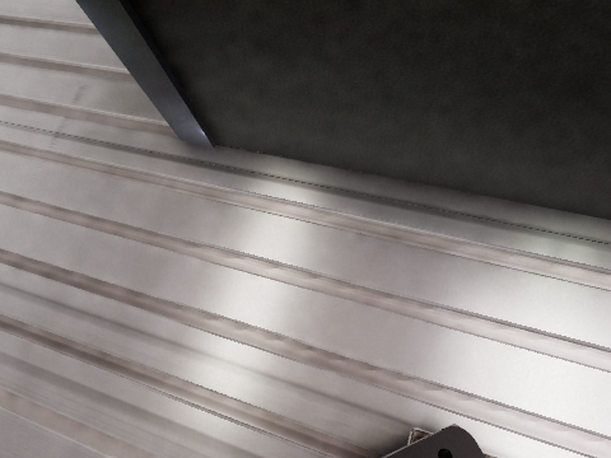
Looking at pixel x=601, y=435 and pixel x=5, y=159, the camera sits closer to pixel x=601, y=435.
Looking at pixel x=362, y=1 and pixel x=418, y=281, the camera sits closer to pixel x=362, y=1.
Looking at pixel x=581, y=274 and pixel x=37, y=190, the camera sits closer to pixel x=581, y=274.
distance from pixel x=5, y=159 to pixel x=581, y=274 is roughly 0.392 m
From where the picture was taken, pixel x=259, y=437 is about 0.227 m away.
